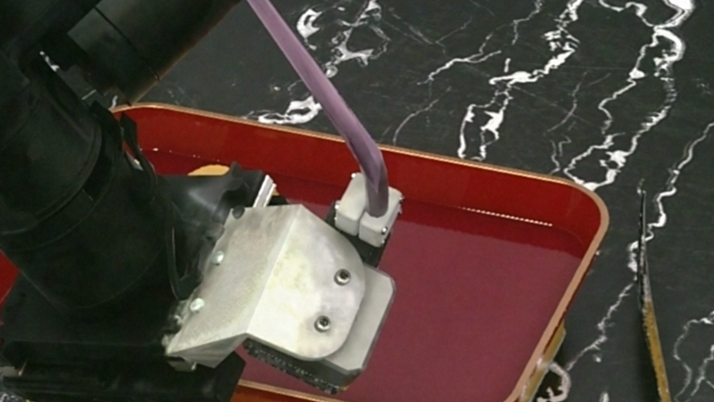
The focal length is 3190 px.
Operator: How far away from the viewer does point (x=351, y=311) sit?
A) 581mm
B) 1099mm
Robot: B
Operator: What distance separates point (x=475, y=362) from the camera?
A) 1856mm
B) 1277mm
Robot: B
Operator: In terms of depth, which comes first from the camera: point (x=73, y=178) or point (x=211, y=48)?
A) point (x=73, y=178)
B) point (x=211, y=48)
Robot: A
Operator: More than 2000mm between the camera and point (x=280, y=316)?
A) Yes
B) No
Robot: B
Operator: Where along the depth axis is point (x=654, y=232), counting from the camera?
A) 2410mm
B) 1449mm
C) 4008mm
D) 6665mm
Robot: B
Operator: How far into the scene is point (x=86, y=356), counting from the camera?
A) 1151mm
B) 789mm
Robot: A
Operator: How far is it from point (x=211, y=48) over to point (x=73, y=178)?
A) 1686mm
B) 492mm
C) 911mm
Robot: B
